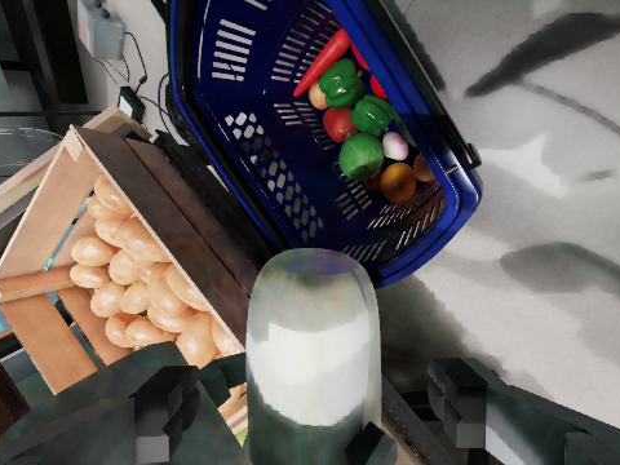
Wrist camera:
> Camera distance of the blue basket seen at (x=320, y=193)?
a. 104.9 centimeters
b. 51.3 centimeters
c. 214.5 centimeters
b
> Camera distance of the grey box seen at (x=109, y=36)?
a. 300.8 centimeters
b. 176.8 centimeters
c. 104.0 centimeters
c
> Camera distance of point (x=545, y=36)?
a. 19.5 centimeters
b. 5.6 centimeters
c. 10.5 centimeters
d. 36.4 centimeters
d
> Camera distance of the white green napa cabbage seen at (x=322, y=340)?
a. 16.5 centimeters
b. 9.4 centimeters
b
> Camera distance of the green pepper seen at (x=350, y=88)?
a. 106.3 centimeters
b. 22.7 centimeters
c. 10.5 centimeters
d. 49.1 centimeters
d
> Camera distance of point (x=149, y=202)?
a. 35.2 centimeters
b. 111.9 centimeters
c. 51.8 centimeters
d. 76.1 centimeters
a
